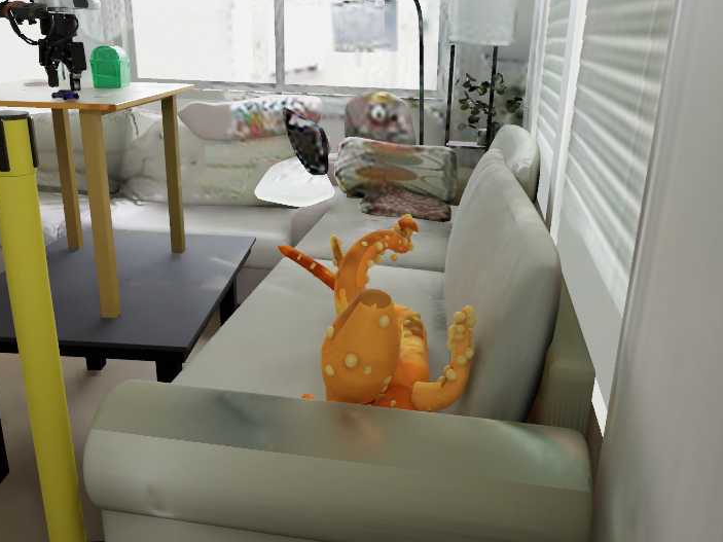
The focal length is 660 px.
Prompt: 71 cm: is the orange octopus at (377, 332) farther than that from the camera?
a: Yes
b: No
Response: a

Prompt: Depth to the green treasure chest at (107, 63), please.
a: 82 cm
b: 174 cm
Response: b

Prompt: I want the one farther from the camera, the spot at (305, 262) or the spot at (150, 246).
a: the spot at (150, 246)
b: the spot at (305, 262)
Response: a

Prompt: Which is further off, the spot at (59, 281) or the spot at (325, 381)?
a: the spot at (59, 281)
b: the spot at (325, 381)
Response: a

Prompt: What depth would a depth sensor at the camera report for the spot at (325, 275)?
a: 249 cm
b: 166 cm
c: 563 cm
d: 375 cm
Response: b

Prompt: How far is the green treasure chest at (107, 63) away from the orange octopus at (377, 332)?
a: 550 cm
b: 328 cm
c: 117 cm
d: 196 cm
Response: c

